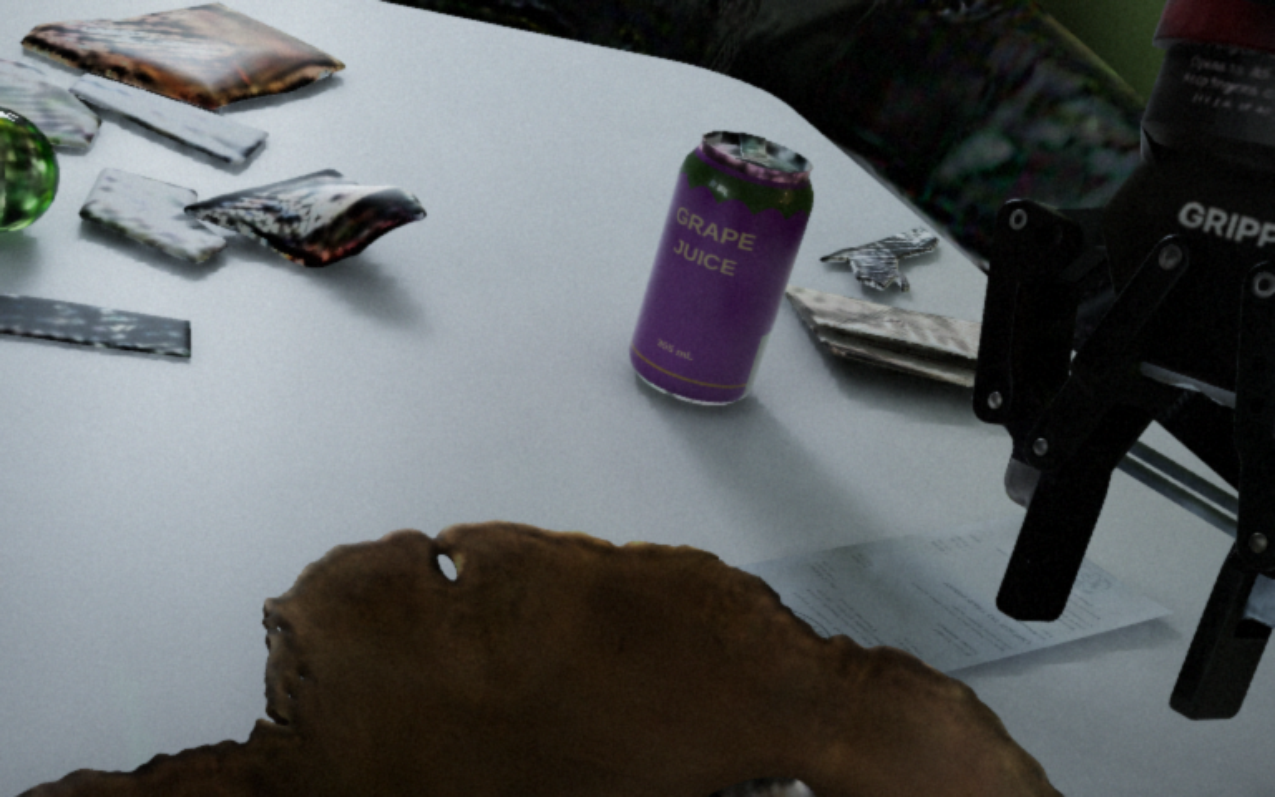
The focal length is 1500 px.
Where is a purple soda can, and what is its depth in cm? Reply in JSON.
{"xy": [732, 311], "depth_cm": 70.7}
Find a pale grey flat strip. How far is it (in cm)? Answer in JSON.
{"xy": [208, 130], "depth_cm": 89.3}
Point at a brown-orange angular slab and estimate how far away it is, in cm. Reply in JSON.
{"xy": [185, 40], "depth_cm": 100.2}
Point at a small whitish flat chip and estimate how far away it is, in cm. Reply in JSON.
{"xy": [150, 224], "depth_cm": 73.6}
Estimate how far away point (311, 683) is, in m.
0.389
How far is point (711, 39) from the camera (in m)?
2.009
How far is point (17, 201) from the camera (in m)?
0.677
